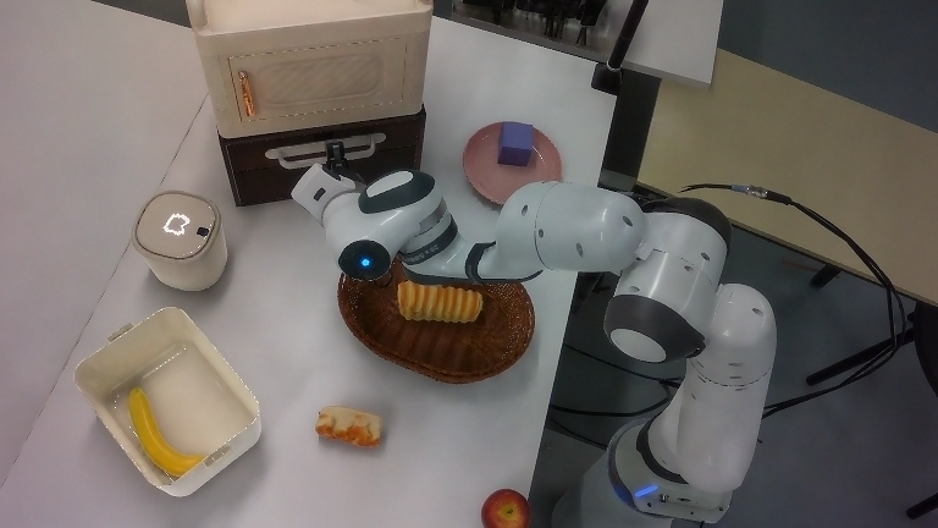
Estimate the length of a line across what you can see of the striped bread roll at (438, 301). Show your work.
True span ≈ 14.9 cm
Edges: (398, 299), (482, 304)
Apparent span = √((482 − 398)² + (304 − 299)²) = 84 px
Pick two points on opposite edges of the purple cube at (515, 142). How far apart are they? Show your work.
True span ≈ 8.2 cm
Edges: (513, 164), (517, 123)
Apparent span = √((517 − 513)² + (164 − 123)²) = 41 px
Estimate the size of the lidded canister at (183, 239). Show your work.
True span ≈ 16.7 cm
Edges: (133, 223), (227, 254)
Apparent span = √((227 − 133)² + (254 − 223)²) = 99 px
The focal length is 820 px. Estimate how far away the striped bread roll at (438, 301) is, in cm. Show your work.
Distance = focal length × true span ÷ apparent span = 820 × 14.9 ÷ 84 = 145.5 cm
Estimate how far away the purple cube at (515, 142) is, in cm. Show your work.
Distance = focal length × true span ÷ apparent span = 820 × 8.2 ÷ 41 = 164.0 cm
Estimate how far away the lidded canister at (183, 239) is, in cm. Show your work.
Distance = focal length × true span ÷ apparent span = 820 × 16.7 ÷ 99 = 138.3 cm
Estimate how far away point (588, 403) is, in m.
2.25
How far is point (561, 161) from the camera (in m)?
1.64
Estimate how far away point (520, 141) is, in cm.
160.0
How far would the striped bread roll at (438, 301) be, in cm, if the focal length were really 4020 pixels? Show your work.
Distance = focal length × true span ÷ apparent span = 4020 × 14.9 ÷ 84 = 713.1 cm
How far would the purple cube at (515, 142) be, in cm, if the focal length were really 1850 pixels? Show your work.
Distance = focal length × true span ÷ apparent span = 1850 × 8.2 ÷ 41 = 370.0 cm
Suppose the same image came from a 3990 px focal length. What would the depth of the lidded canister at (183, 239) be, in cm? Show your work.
Distance = focal length × true span ÷ apparent span = 3990 × 16.7 ÷ 99 = 673.1 cm
